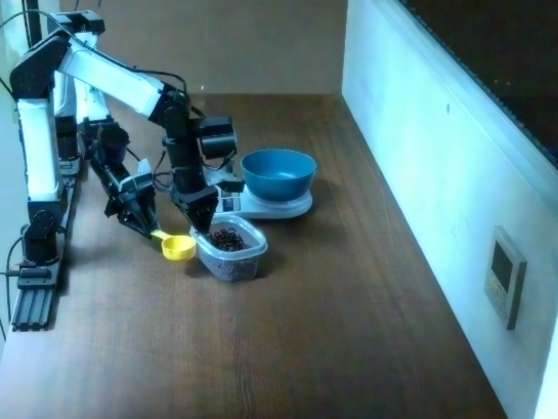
[request] The yellow scoop at column 185, row 249 is how far from the camera? Use m.
[reply] roughly 1.76 m
[request] Work out how far the blue bowl at column 258, row 171 is from the camera's viewpoint. Use m.
[reply] roughly 2.14 m
[request] Work out how far the translucent plastic container at column 237, row 266 is from the yellow scoop at column 185, row 249. Use m.
[reply] roughly 0.10 m
[request] I'm trying to figure out if the spot at pixel column 548, row 369 or the translucent plastic container at column 237, row 266 is closer to the camera. Which?
[reply] the spot at pixel column 548, row 369
[request] What's the distance to the spot at pixel column 376, row 365 from the camera position? Use m.
[reply] roughly 1.58 m
[request] Find which of the spot at pixel column 292, row 225 and the spot at pixel column 92, row 347 lies farther from the camera.
[reply] the spot at pixel column 292, row 225
